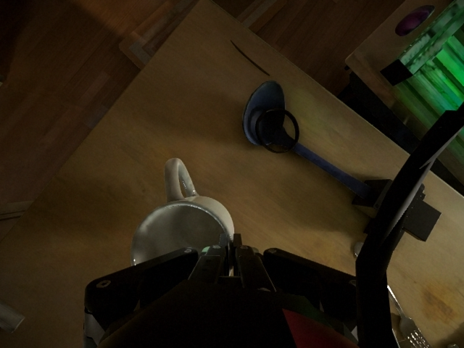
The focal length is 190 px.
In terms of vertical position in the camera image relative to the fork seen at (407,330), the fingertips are further up.
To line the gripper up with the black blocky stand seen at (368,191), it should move 7.8 in right and 1.6 in up.
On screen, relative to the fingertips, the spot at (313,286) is lower.
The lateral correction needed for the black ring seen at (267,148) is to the right.
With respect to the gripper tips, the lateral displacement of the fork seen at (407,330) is 10.7 in right.
